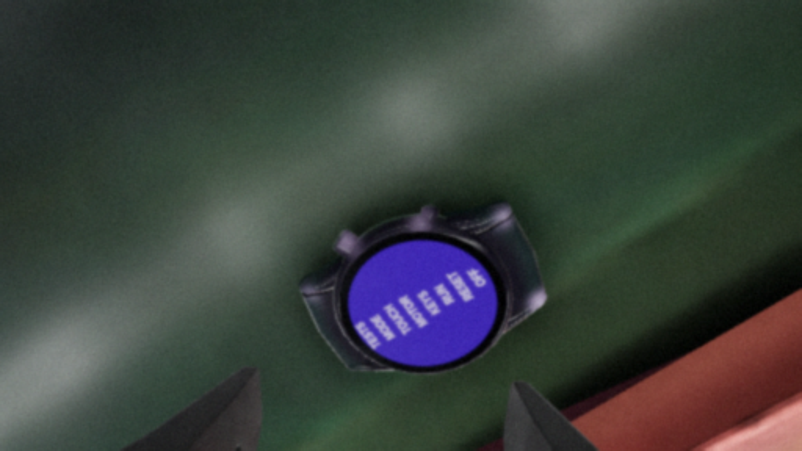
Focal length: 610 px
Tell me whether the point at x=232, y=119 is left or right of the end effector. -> The point at x=232, y=119? left.
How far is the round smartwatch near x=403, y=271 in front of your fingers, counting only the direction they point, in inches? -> Approx. 1.1 in.
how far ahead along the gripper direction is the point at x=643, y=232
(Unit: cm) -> About 3.9 cm, forward only.
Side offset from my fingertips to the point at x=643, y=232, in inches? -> 2.3 in to the right.
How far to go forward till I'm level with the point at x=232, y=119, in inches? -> 1.6 in or so.
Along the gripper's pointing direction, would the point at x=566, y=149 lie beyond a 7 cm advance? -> No
